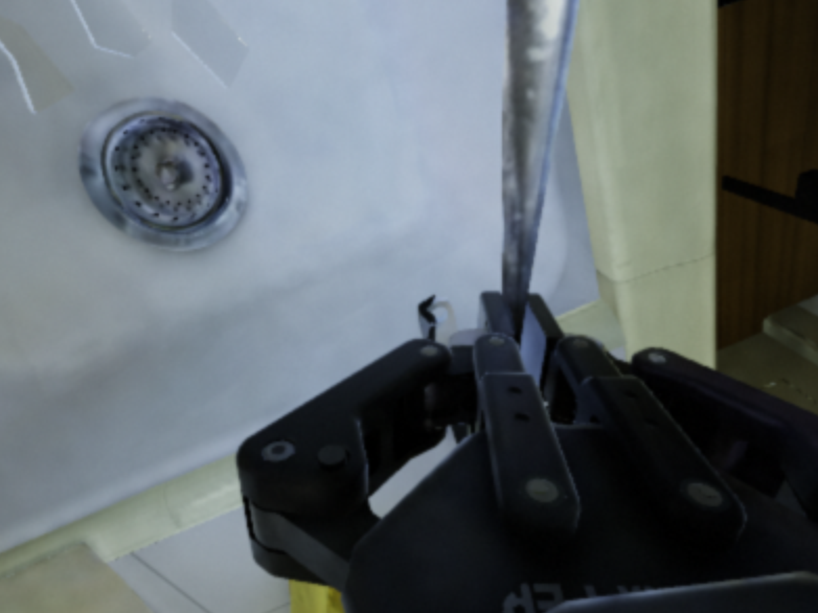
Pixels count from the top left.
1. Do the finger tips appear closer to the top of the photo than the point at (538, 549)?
Yes
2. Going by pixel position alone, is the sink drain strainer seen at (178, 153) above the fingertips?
Yes
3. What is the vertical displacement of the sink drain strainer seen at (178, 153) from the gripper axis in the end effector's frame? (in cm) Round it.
Up: 3 cm
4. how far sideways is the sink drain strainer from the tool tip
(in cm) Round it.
Left: 22 cm
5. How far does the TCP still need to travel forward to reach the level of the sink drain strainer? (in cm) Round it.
23 cm
